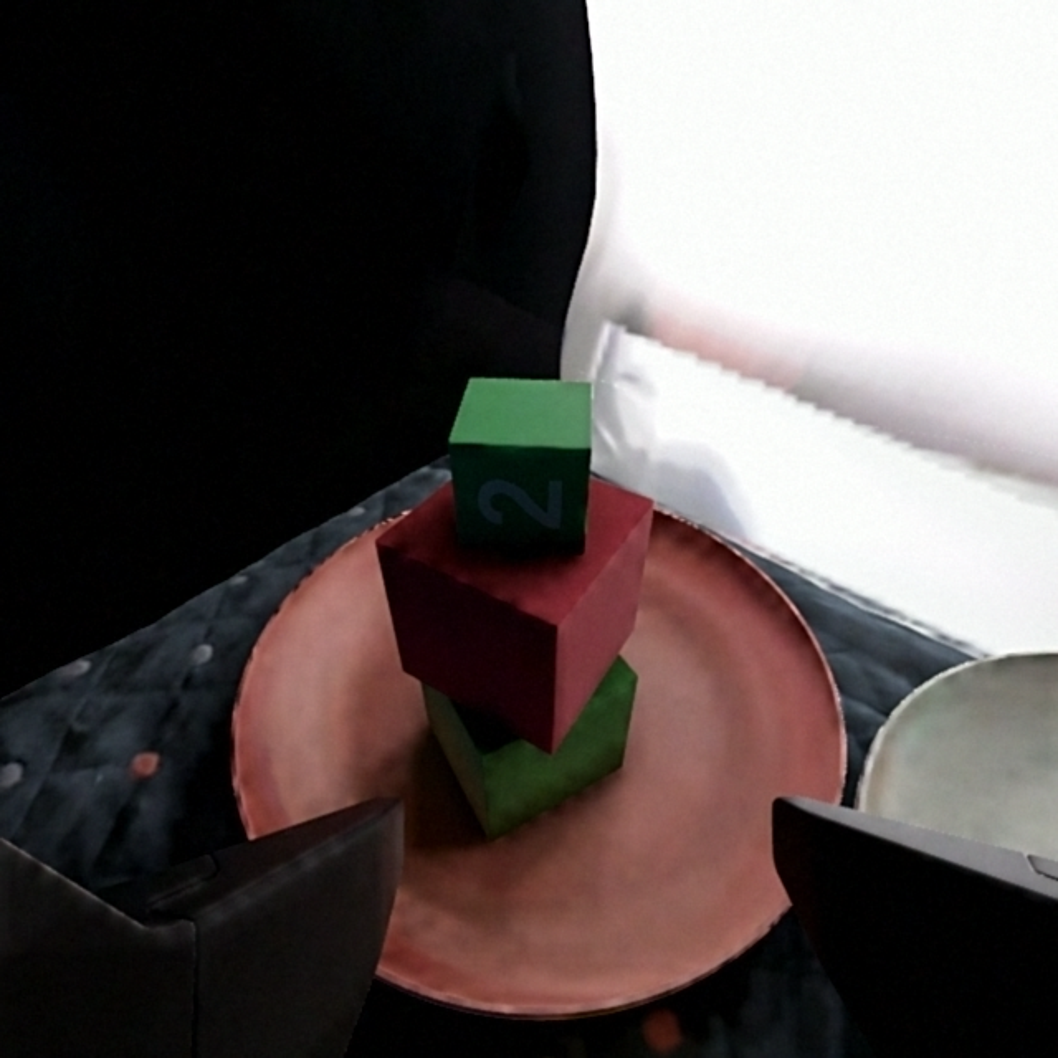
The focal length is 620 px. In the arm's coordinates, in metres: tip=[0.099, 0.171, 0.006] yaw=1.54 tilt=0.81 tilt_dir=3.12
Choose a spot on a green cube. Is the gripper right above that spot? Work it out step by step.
Green cube: pixel (475, 743)
Where the gripper would land: (568, 992)
Error right in the image ~ -0.022 m
Error up in the image ~ 0.044 m
Image right, in the arm's axes = (cos(yaw), sin(yaw)) = (cos(1.54), sin(1.54)) = (0.031, 1.000)
Image up, in the arm's axes = (-sin(yaw), cos(yaw)) = (-1.000, 0.031)
Move = error right * image right + error up * image up = -0.022 * (0.031, 1.000) + 0.044 * (-1.000, 0.031) = (-0.045, -0.021) m
New position = tip + move = (0.099, 0.171) + (-0.045, -0.021) = (0.054, 0.150) m
Distance to move = sqrt((-0.045)**2 + (-0.021)**2) = 0.050 m
Lined up (within 0.02 m)? 0.050 >= 0.02, so no
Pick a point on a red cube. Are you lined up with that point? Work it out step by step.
Red cube: pixel (480, 642)
Where the gripper would land: (568, 992)
Error right in the image ~ -0.021 m
Error up in the image ~ 0.050 m
Image right, in the arm's axes = (cos(yaw), sin(yaw)) = (cos(1.54), sin(1.54)) = (0.031, 1.000)
Image up, in the arm's axes = (-sin(yaw), cos(yaw)) = (-1.000, 0.031)
Move = error right * image right + error up * image up = -0.021 * (0.031, 1.000) + 0.050 * (-1.000, 0.031) = (-0.051, -0.019) m
New position = tip + move = (0.099, 0.171) + (-0.051, -0.019) = (0.048, 0.152) m
Distance to move = sqrt((-0.051)**2 + (-0.019)**2) = 0.054 m
Lined up (within 0.02 m)? 0.054 >= 0.02, so no
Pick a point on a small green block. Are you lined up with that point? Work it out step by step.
Small green block: pixel (505, 422)
Where the gripper would land: (568, 992)
Error right in the image ~ -0.013 m
Error up in the image ~ 0.071 m
Image right, in the arm's axes = (cos(yaw), sin(yaw)) = (cos(1.54), sin(1.54)) = (0.031, 1.000)
Image up, in the arm's axes = (-sin(yaw), cos(yaw)) = (-1.000, 0.031)
Move = error right * image right + error up * image up = -0.013 * (0.031, 1.000) + 0.071 * (-1.000, 0.031) = (-0.071, -0.011) m
New position = tip + move = (0.099, 0.171) + (-0.071, -0.011) = (0.028, 0.160) m
Distance to move = sqrt((-0.071)**2 + (-0.011)**2) = 0.072 m
Lined up (within 0.02 m)? 0.072 >= 0.02, so no
